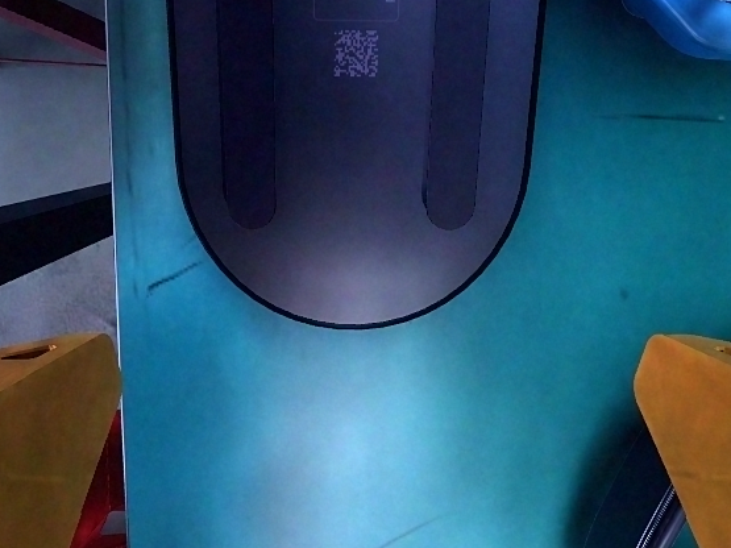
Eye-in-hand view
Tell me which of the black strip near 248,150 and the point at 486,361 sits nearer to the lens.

The nearer one is the black strip near 248,150.

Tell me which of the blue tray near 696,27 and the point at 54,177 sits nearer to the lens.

The nearer one is the blue tray near 696,27.

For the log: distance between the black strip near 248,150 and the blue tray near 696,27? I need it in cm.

11.3 centimetres

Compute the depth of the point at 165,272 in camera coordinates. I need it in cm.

16.7 centimetres from the camera.

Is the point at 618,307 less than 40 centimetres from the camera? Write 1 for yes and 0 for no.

1

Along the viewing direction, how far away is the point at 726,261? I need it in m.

0.174 metres, roughly.

